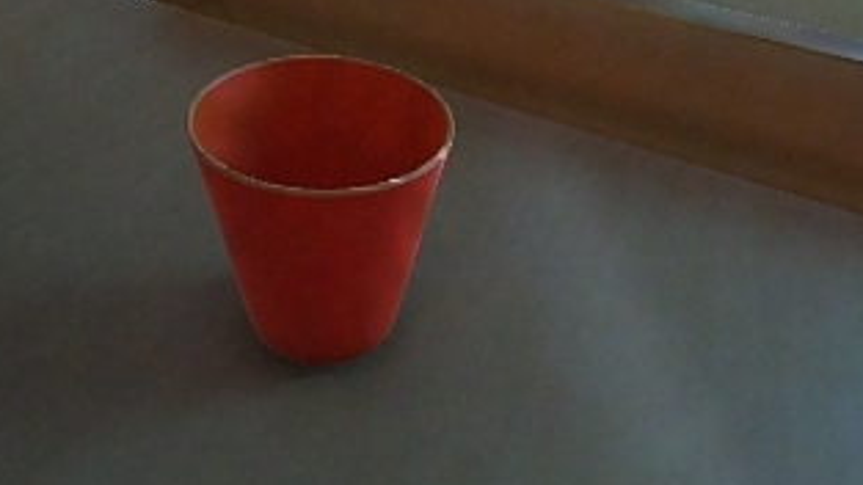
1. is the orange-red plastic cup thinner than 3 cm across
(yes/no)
No.
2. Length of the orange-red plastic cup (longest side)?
10 cm.
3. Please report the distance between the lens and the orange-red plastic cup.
18 cm.
